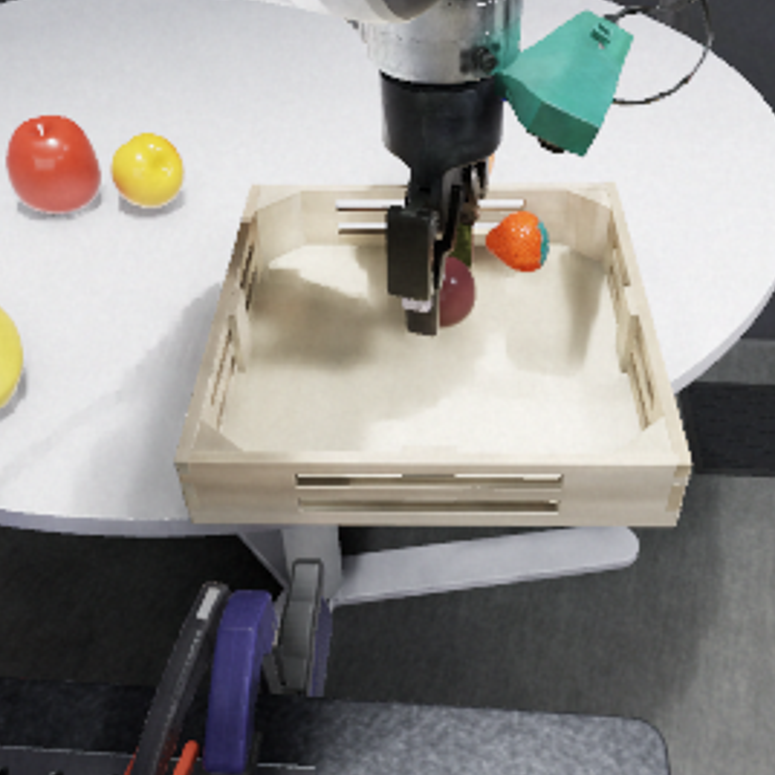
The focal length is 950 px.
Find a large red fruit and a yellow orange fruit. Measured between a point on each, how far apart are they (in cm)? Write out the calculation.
Large red fruit: pixel (47, 183), depth ≈ 77.4 cm
Yellow orange fruit: pixel (157, 177), depth ≈ 77.8 cm
Offset in the image plane ≈ 8.9 cm
Depth offset = 77.8 - 77.4 = 0.4 cm
Total distance = √(offset in the image plane² + depth offset²) = √(8.9² + 0.4²) = 8.9 cm
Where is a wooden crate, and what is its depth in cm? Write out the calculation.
Location: (368, 420)
Opposite edges: (202, 354), (661, 354)
Size in pixels = 661 - 202 = 459 px
Physical size ≈ 28.2 cm
Distance = focal length × physical size / size in pixels = 950 × 28.2 / 459 = 58.4 cm
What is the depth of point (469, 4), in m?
0.491
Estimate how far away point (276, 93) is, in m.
0.974
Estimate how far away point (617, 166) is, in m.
0.851
